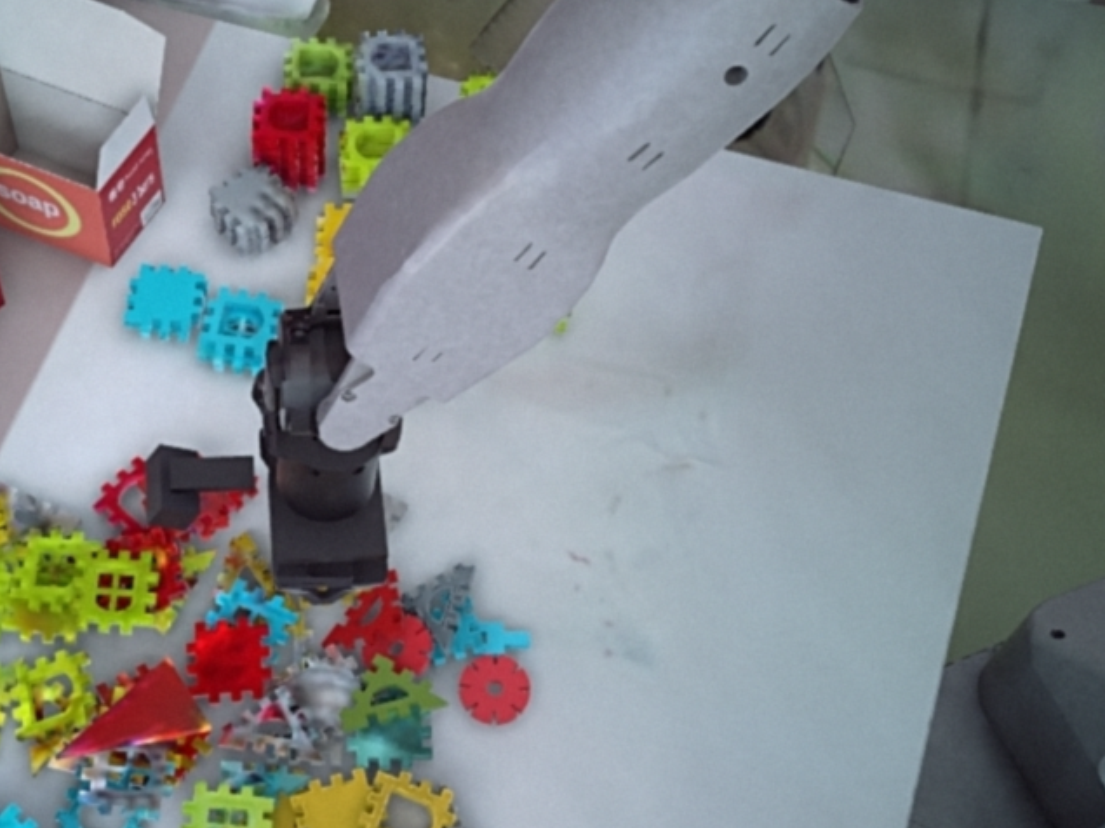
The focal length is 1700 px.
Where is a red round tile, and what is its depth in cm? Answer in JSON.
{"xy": [505, 674], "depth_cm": 104.7}
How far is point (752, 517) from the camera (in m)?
1.118
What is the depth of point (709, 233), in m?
1.237
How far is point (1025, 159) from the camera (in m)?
1.891
